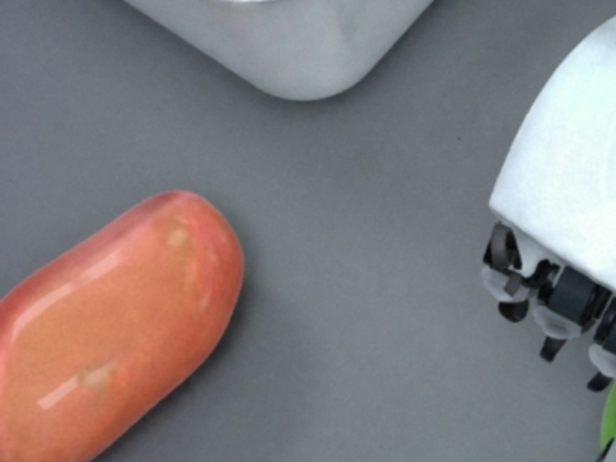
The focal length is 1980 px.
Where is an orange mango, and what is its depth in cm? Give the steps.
Position in the image: (88, 371)
Opposite edges: (43, 266), (159, 401)
Span in the image = √((159 − 43)² + (401 − 266)²) = 178 px
True span ≈ 6.5 cm
Distance from the camera = focal length × true span ÷ span in the image = 1980 × 6.5 ÷ 178 = 72.3 cm
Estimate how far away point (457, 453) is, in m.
0.737
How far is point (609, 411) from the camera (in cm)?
67.6
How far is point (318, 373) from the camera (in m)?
0.757
